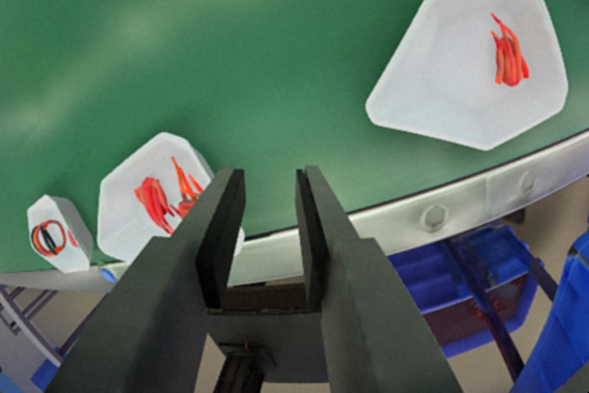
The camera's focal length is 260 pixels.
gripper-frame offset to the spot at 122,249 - Left: 12.2cm, down: 8.6cm, forward: 6.9cm.
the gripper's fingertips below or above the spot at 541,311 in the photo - Above.
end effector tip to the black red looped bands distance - 27.4cm.
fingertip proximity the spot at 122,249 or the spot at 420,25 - The spot at 420,25.
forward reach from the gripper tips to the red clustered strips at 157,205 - 6.8cm.
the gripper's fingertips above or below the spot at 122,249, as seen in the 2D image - Above.
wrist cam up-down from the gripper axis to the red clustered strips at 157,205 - Down: 4.5cm.
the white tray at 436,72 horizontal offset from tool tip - Right: 8.9cm.
